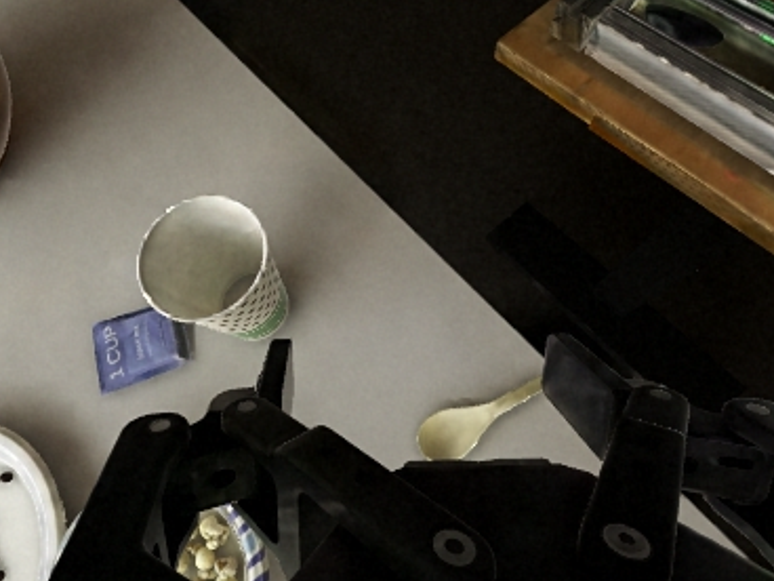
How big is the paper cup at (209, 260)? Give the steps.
Physical size ≈ 9.8 cm
Edge pixels: (142, 242), (281, 280)
Size in the image = √((281 - 142)² + (280 - 242)²) = 144 px
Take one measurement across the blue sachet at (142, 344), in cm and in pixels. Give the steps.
Physical size ≈ 8.1 cm
Edge pixels: (95, 359), (184, 332)
Size in the image = √((184 - 95)² + (359 - 332)²) = 93 px
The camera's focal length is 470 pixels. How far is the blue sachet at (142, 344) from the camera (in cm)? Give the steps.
Depth = focal length · physical size / size in the image = 470 · 8.1 / 93 = 40.9 cm
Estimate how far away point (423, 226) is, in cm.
132.9
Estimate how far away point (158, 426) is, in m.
0.10
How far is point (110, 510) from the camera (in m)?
0.08
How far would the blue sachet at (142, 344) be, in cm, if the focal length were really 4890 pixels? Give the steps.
Depth = focal length · physical size / size in the image = 4890 · 8.1 / 93 = 425.9 cm
